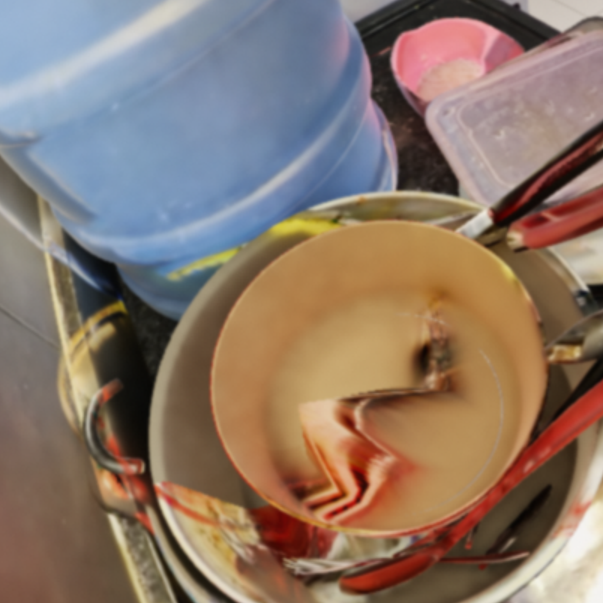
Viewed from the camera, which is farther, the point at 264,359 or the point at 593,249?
the point at 593,249

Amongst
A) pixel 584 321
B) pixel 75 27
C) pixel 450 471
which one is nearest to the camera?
pixel 75 27

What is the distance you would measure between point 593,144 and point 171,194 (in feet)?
0.77

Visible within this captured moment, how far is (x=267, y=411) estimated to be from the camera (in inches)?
14.11

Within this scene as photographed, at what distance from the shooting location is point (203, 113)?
0.28m

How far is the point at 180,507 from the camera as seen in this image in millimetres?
295

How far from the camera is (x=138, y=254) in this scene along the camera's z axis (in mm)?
361

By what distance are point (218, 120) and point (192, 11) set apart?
6.7 cm

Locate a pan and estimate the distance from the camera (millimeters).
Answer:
(323, 444), 347 millimeters

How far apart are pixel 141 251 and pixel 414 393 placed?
20.1cm

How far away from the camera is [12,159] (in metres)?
0.31

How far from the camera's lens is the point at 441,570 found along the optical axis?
0.33 metres

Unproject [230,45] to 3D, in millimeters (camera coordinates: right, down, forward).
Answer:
(-38, -130, 261)

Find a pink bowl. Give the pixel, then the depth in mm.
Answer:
(443,38), 516 mm

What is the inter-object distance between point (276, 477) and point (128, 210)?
7.27 inches

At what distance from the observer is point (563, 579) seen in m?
0.43

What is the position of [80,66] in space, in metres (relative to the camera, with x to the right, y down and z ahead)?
(-0.106, -0.108, 0.231)

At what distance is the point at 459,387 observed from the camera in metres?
0.34

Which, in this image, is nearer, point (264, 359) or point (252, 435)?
point (252, 435)

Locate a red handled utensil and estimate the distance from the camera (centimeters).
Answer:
(537, 228), 26.9 centimeters
